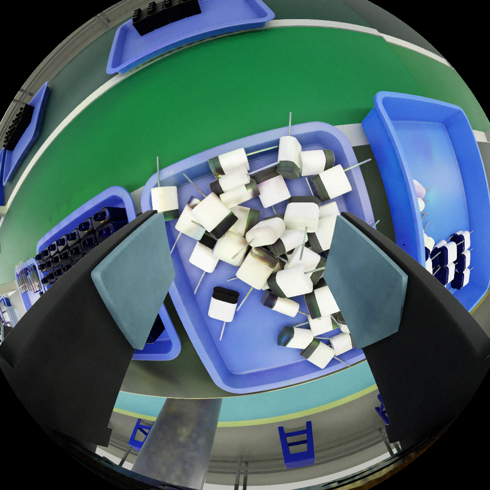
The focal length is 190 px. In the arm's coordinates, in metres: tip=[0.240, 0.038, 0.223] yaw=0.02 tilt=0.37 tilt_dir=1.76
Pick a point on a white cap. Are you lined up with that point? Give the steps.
White cap: pixel (222, 299)
Spot straight below the gripper: (254, 229)
Error right in the image ≈ -0.044 m
Error up in the image ≈ -0.102 m
Image right, in the arm's axes = (cos(yaw), sin(yaw)) = (cos(0.02), sin(0.02)) = (1.000, 0.020)
Image up, in the arm's axes = (-sin(yaw), cos(yaw)) = (-0.020, 1.000)
Move = error right × image right + error up × image up = -0.044 × (1.000, 0.020) + (-0.102) × (-0.020, 1.000) = (-0.042, -0.103) m
Goal = tip + move = (0.240, 0.038) + (-0.042, -0.103) = (0.198, -0.065) m
Length of the move = √((-0.042)² + (-0.103)²) = 0.111 m
Lined up (within 0.02 m)? 0.111 ≥ 0.02, so no
